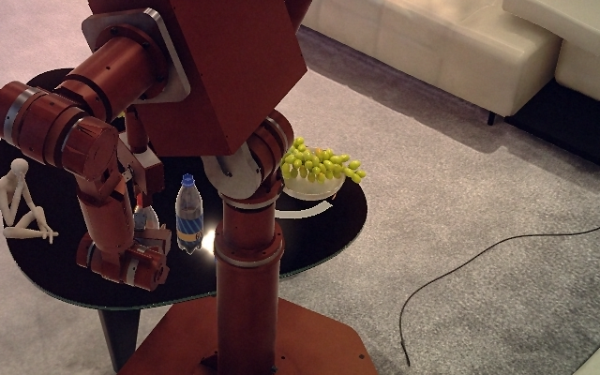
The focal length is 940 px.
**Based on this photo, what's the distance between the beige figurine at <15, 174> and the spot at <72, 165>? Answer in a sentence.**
Between the beige figurine at <15, 174> and the spot at <72, 165>, the distance is 99 cm.

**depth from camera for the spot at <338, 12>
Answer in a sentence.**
From the viewpoint of this photo, the spot at <338, 12> is 352 cm away.

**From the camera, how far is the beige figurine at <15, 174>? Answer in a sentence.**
From where the picture was taken, the beige figurine at <15, 174> is about 222 cm away.

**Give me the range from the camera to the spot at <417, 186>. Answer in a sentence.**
The photo places the spot at <417, 186> at a depth of 312 cm.

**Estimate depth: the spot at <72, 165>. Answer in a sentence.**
The photo places the spot at <72, 165> at a depth of 129 cm.

